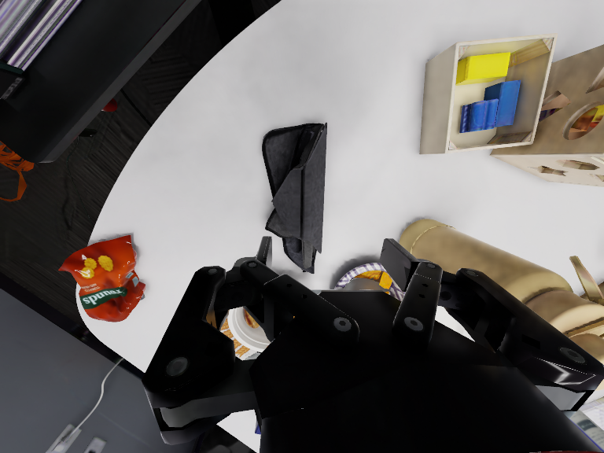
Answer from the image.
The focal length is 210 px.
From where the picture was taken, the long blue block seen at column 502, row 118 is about 31.8 centimetres away.
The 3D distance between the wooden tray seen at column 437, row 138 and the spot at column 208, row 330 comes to 37.3 centimetres.
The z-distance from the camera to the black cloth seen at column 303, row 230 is 32.4 centimetres.
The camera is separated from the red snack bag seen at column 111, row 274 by 35.6 centimetres.
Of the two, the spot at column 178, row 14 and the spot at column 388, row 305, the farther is the spot at column 178, row 14.
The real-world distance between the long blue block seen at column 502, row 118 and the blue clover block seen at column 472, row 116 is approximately 4.8 centimetres.
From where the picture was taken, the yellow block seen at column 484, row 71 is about 29.7 centimetres away.
